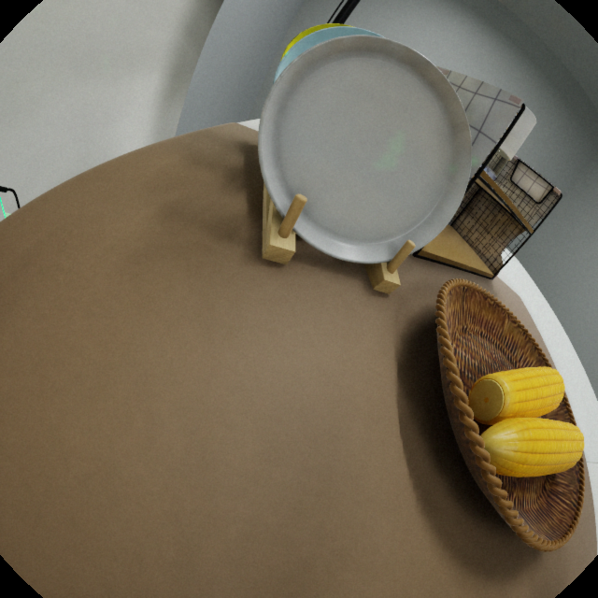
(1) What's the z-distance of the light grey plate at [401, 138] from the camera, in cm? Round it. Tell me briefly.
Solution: Around 18 cm.
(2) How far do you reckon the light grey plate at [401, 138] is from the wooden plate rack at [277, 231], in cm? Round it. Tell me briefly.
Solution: About 13 cm.
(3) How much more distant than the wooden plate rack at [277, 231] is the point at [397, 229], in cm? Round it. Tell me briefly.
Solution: Close to 4 cm.
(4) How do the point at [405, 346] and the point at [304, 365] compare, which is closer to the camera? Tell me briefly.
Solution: The point at [304, 365], I think.
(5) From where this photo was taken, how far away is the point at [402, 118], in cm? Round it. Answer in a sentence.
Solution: It's roughly 17 cm from the lens.
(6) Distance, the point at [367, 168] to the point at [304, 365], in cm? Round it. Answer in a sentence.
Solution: It comes to 15 cm.
